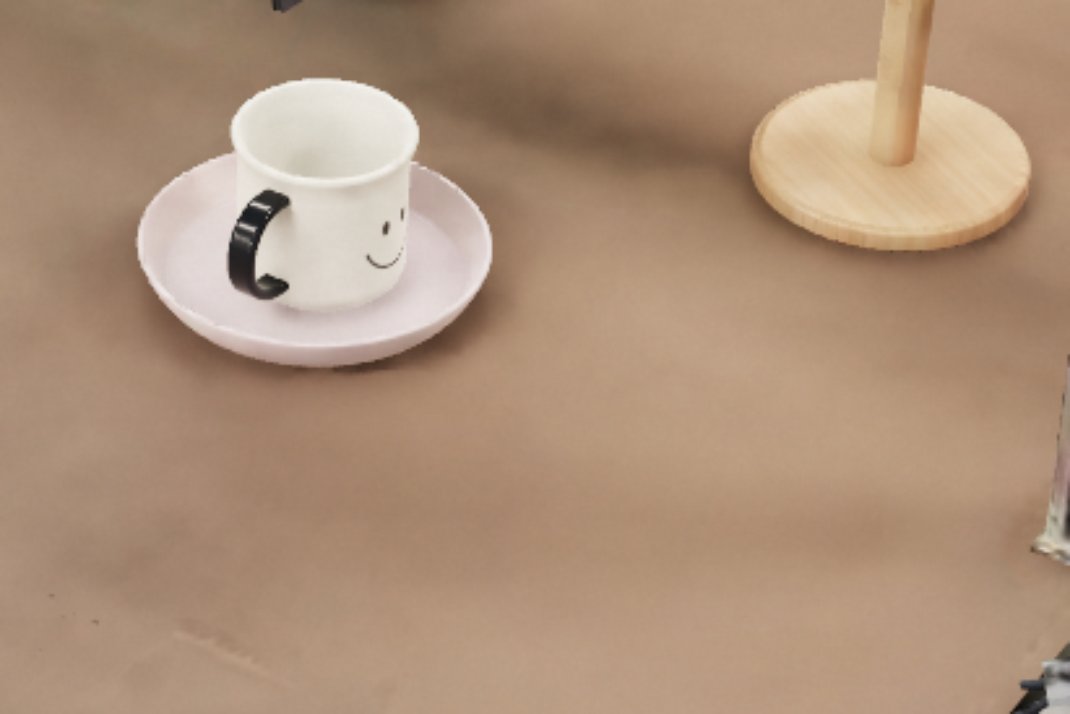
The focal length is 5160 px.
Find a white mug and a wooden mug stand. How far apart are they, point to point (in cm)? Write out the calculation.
White mug: pixel (331, 243), depth ≈ 261.7 cm
Wooden mug stand: pixel (868, 183), depth ≈ 273.4 cm
Difference across the image ≈ 28.9 cm
Depth difference = 273.4 - 261.7 = 11.7 cm
Distance = √(difference across the image² + depth difference²) = √(28.9² + 11.7²) = 31.2 cm
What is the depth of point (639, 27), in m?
2.878
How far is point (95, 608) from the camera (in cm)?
246.1
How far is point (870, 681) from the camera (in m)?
2.427
